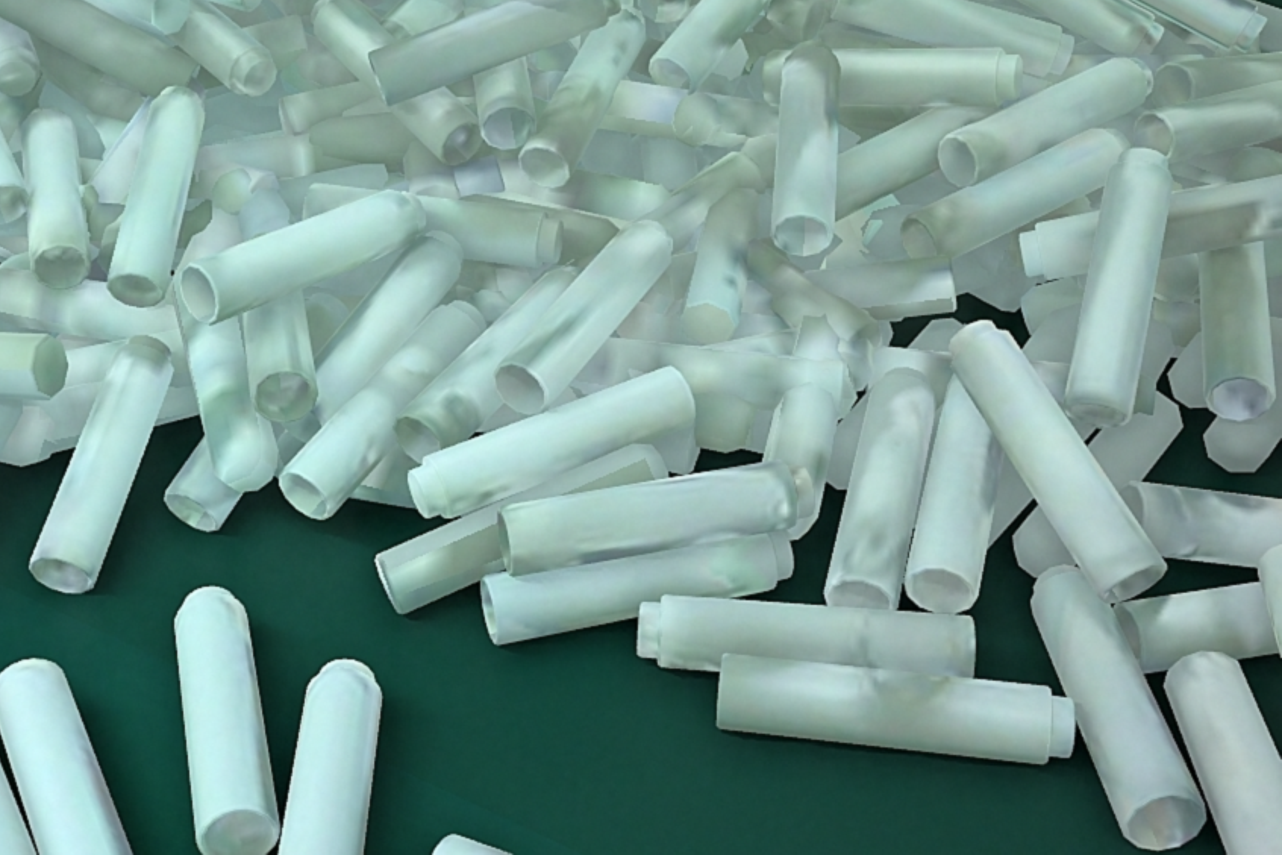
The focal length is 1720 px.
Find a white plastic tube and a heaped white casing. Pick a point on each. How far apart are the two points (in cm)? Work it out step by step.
White plastic tube: at (212, 675), depth ≈ 41.0 cm
Heaped white casing: at (1044, 454), depth ≈ 43.5 cm
Gap across the image ≈ 21.2 cm
Depth gap = 43.5 − 41.0 = 2.5 cm
Straight-line distance = √(gap across the image² + depth gap²) = √(21.2² + 2.5²) = 21.3 cm
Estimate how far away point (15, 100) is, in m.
0.590
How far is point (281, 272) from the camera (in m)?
0.481
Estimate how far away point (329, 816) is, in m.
0.371
